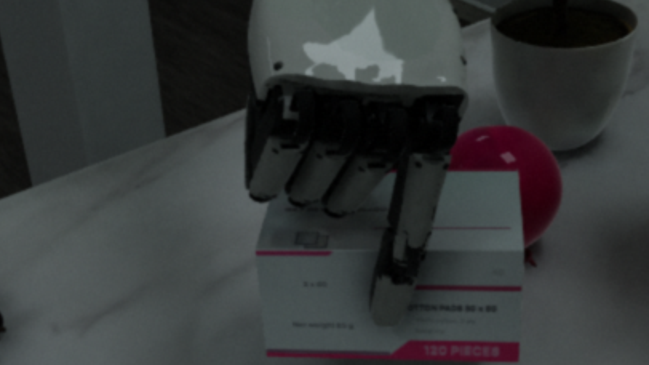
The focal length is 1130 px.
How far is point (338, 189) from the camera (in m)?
0.500
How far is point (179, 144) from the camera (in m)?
0.847
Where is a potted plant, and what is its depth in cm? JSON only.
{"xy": [573, 39], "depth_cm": 75.8}
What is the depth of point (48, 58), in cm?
121.6
